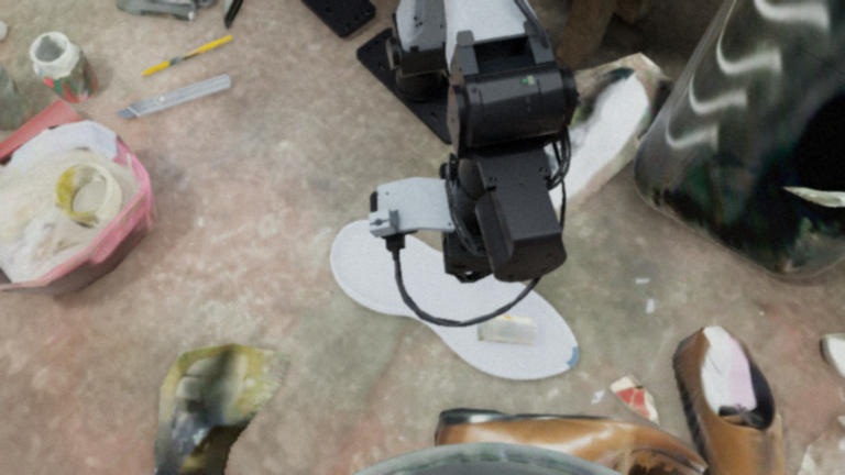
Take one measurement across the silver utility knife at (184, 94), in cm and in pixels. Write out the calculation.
Physical size ≈ 15.9 cm
Edges: (118, 115), (231, 80)
Size in the image = √((231 - 118)² + (115 - 80)²) = 118 px
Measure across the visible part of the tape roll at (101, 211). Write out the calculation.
Physical size ≈ 6.6 cm
Edges: (67, 216), (109, 173)
Size in the image = √((109 - 67)² + (216 - 173)²) = 60 px
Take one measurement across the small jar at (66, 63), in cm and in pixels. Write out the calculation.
Physical size ≈ 6.4 cm
Edges: (46, 84), (81, 49)
Size in the image = √((81 - 46)² + (84 - 49)²) = 49 px
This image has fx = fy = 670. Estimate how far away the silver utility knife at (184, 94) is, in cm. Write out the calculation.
Depth = focal length × physical size / size in the image = 670 × 15.9 / 118 = 90.3 cm
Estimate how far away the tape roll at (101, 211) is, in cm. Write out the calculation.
Depth = focal length × physical size / size in the image = 670 × 6.6 / 60 = 73.7 cm
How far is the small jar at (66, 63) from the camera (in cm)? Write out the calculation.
Depth = focal length × physical size / size in the image = 670 × 6.4 / 49 = 87.5 cm
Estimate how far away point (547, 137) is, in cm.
50.5
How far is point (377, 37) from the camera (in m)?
0.97
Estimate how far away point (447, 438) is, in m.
0.74
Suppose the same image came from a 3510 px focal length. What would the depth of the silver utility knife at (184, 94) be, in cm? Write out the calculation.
Depth = focal length × physical size / size in the image = 3510 × 15.9 / 118 = 473.0 cm
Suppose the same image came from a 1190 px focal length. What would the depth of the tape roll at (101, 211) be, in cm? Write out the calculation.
Depth = focal length × physical size / size in the image = 1190 × 6.6 / 60 = 130.9 cm
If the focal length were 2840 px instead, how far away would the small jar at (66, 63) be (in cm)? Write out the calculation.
Depth = focal length × physical size / size in the image = 2840 × 6.4 / 49 = 370.9 cm
